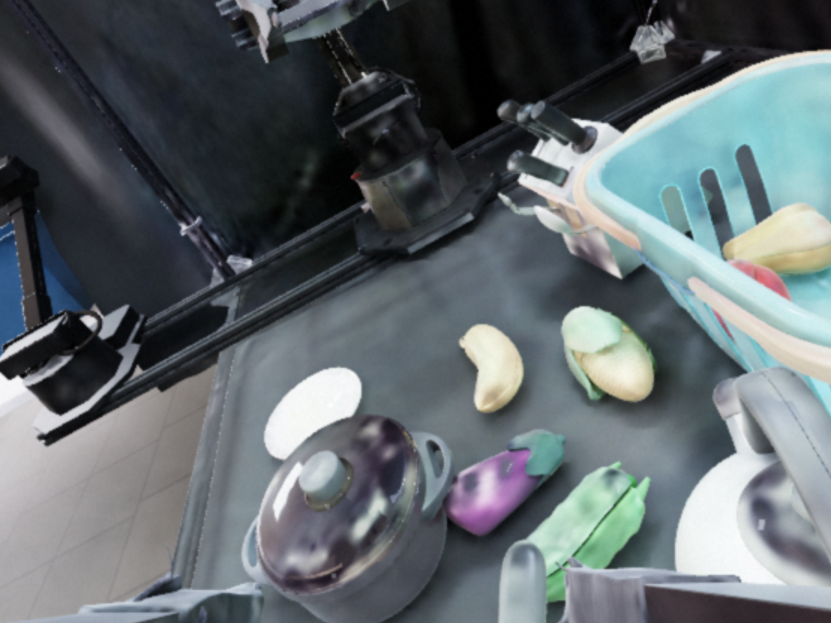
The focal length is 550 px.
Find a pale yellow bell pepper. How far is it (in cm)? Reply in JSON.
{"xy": [795, 252], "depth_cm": 35.8}
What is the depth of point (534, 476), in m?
0.330
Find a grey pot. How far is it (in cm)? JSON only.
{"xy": [420, 551], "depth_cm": 31.5}
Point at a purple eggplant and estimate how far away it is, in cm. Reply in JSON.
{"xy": [479, 487], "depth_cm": 32.8}
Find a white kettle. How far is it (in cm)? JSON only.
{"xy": [753, 407], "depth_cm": 19.8}
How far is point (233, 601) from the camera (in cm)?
7.6
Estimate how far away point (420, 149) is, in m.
0.659
